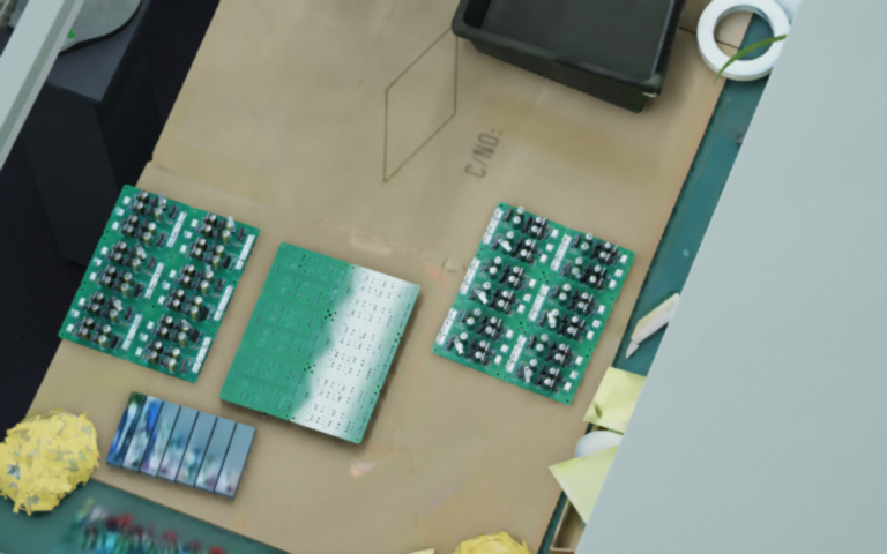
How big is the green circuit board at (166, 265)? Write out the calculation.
Real span ≈ 20.5 cm
Opposite edges: (127, 358), (191, 206)
Apparent span = √((191 - 127)² + (358 - 206)²) = 165 px
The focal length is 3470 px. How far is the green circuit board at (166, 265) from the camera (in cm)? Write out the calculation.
Depth = focal length × real span / apparent span = 3470 × 20.5 / 165 = 431.1 cm
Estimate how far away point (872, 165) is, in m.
3.140
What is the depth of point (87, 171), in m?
4.576
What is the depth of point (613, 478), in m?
3.032
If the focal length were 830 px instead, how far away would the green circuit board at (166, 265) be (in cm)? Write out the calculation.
Depth = focal length × real span / apparent span = 830 × 20.5 / 165 = 103.1 cm
